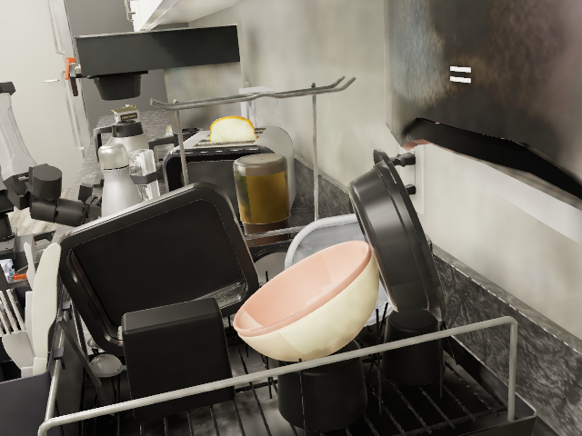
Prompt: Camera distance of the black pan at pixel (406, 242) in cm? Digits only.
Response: 48.9

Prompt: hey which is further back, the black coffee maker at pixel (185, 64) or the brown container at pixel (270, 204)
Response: black coffee maker

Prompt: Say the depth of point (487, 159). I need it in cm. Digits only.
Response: 27.4

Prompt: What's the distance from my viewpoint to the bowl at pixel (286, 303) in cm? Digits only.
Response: 58.6

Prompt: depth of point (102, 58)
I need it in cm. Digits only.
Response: 159.4

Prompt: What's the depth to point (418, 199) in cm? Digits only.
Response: 81.2

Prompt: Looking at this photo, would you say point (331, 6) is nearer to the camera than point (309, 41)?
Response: Yes.

